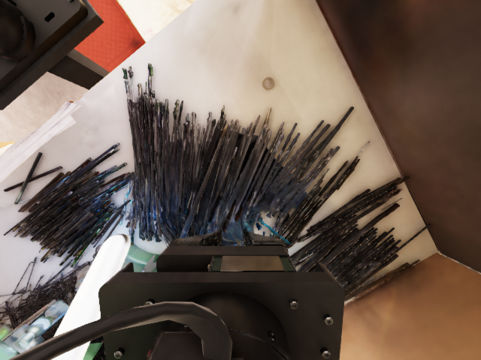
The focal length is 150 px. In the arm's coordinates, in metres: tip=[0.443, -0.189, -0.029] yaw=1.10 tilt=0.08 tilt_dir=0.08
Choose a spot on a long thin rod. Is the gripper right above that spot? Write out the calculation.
Long thin rod: pixel (250, 158)
Spot straight below the gripper: (233, 211)
Gap right in the picture ≈ 0.026 m
Gap up in the picture ≈ 0.084 m
Picture right, in the arm's axes = (cos(yaw), sin(yaw)) = (cos(1.10), sin(1.10)) = (0.454, 0.891)
Picture up, in the arm's axes = (-sin(yaw), cos(yaw)) = (-0.891, 0.454)
Move = gap right × picture right + gap up × picture up = 0.026 × (0.454, 0.891) + 0.084 × (-0.891, 0.454) = (-0.063, 0.061) m
Target = tip + move = (0.443, -0.189) + (-0.063, 0.061) = (0.380, -0.128) m
Distance to move = √((-0.063)² + 0.061²) = 0.088 m
Lined up (within 0.02 m)? 0.088 ≥ 0.02, so no
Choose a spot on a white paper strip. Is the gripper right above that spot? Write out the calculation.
White paper strip: pixel (14, 154)
Spot straight below the gripper: (233, 211)
Gap right in the picture ≈ -0.339 m
Gap up in the picture ≈ 0.088 m
Picture right, in the arm's axes = (cos(yaw), sin(yaw)) = (cos(1.10), sin(1.10)) = (0.454, 0.891)
Picture up, in the arm's axes = (-sin(yaw), cos(yaw)) = (-0.891, 0.454)
Move = gap right × picture right + gap up × picture up = -0.339 × (0.454, 0.891) + 0.088 × (-0.891, 0.454) = (-0.232, -0.262) m
Target = tip + move = (0.443, -0.189) + (-0.232, -0.262) = (0.211, -0.451) m
Distance to move = √((-0.232)² + (-0.262)²) = 0.350 m
Lined up (within 0.02 m)? 0.350 ≥ 0.02, so no
